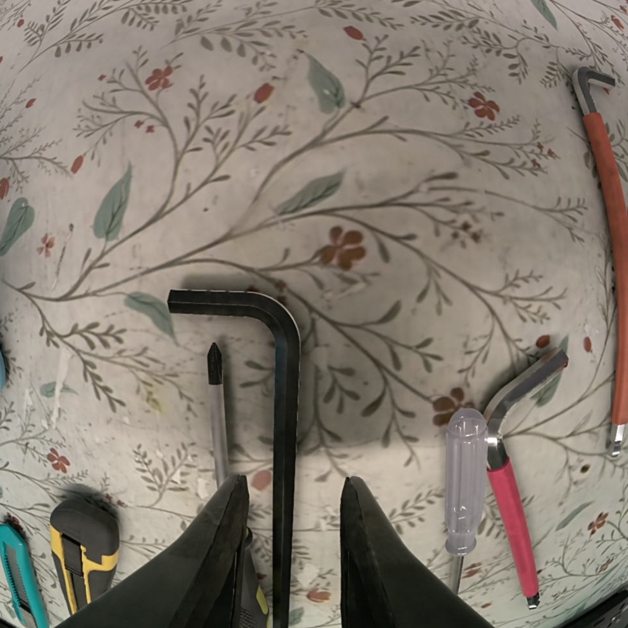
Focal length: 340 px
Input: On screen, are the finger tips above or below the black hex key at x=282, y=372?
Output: below
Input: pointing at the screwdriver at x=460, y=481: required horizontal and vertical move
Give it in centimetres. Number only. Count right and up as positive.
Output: 6.1, -1.5
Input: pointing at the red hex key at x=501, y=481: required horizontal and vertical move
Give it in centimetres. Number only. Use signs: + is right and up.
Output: 8.3, -2.3
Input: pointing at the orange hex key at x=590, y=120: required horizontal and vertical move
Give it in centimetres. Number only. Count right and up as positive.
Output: 14.2, 12.9
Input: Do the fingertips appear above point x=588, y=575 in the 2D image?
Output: yes
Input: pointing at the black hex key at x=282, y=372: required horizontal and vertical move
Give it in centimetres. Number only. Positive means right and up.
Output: -0.5, 2.4
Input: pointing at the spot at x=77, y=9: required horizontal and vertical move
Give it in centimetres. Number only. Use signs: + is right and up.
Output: -12.9, 20.0
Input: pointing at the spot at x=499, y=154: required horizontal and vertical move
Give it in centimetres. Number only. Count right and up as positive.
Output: 8.2, 10.0
